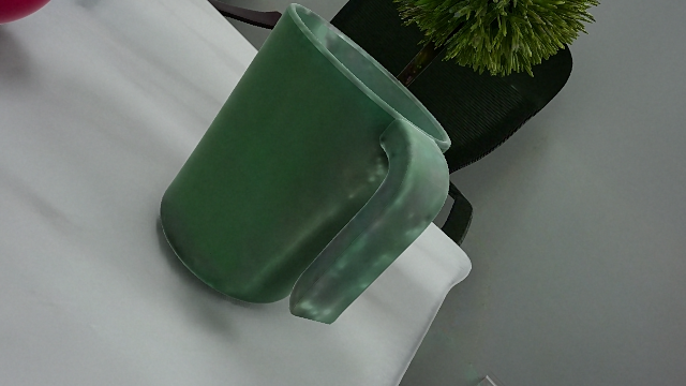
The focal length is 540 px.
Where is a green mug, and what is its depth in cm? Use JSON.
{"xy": [288, 204], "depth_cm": 20.8}
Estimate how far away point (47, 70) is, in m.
0.276
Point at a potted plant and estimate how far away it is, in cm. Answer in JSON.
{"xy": [473, 32], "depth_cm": 31.5}
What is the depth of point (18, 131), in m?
0.225
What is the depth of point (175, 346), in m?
0.195
